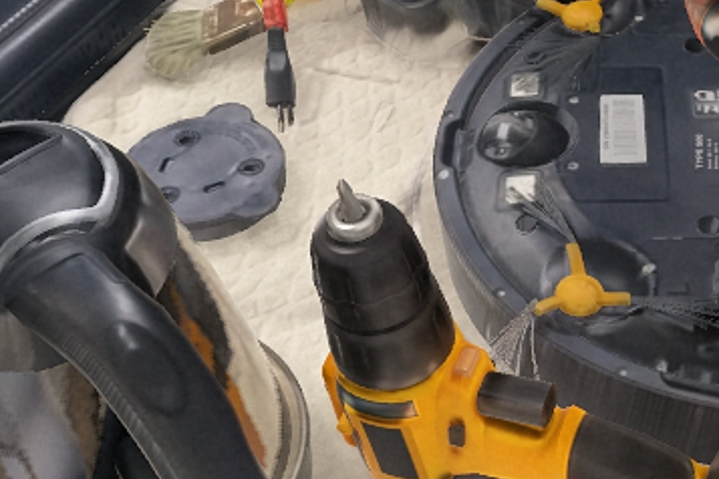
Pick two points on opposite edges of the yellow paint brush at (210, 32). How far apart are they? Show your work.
Actual size ~ 7.9 cm
Endpoints: (145, 52), (263, 18)
Apparent size = sqrt((263 - 145)**2 + (52 - 18)**2) = 123 px
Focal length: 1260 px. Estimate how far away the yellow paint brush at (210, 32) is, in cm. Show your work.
Depth = focal length * actual size / apparent size = 1260 * 7.9 / 123 = 80.9 cm
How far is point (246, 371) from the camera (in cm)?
51.5
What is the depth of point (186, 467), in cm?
40.8
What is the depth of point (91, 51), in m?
0.763
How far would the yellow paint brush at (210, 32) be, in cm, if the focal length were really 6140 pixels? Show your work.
Depth = focal length * actual size / apparent size = 6140 * 7.9 / 123 = 394.4 cm
